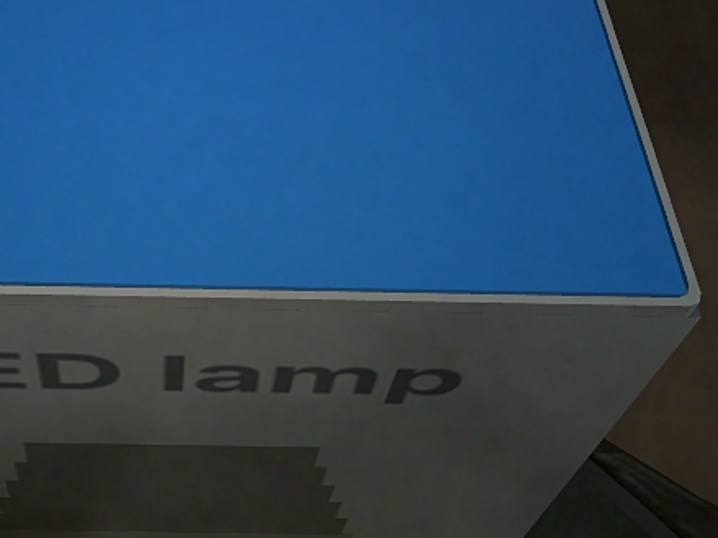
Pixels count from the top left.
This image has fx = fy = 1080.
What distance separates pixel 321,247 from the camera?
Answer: roughly 72 millimetres
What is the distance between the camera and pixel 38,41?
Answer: roughly 78 millimetres
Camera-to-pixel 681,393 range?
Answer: roughly 182 millimetres
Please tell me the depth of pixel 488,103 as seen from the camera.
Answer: roughly 81 millimetres
